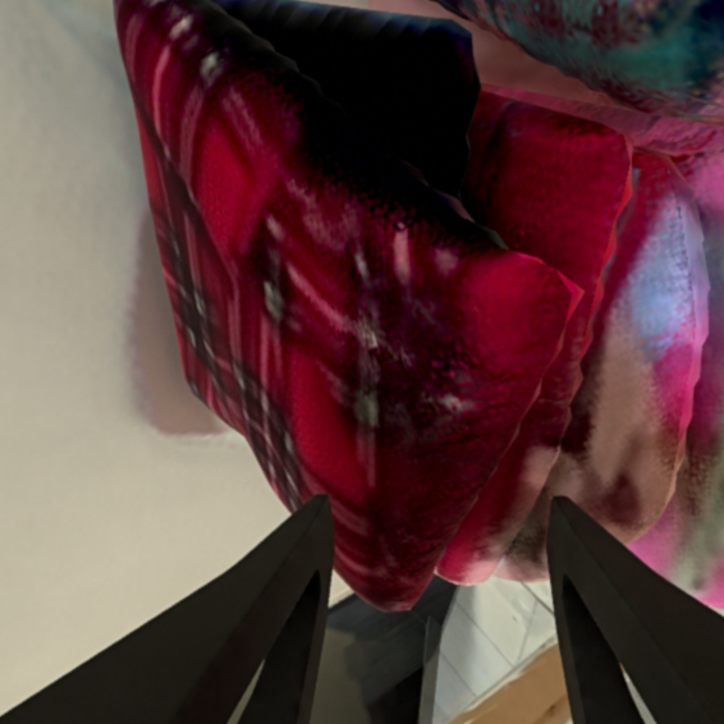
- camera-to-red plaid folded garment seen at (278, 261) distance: 123 millimetres.
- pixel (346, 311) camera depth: 110 millimetres.
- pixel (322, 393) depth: 127 millimetres.
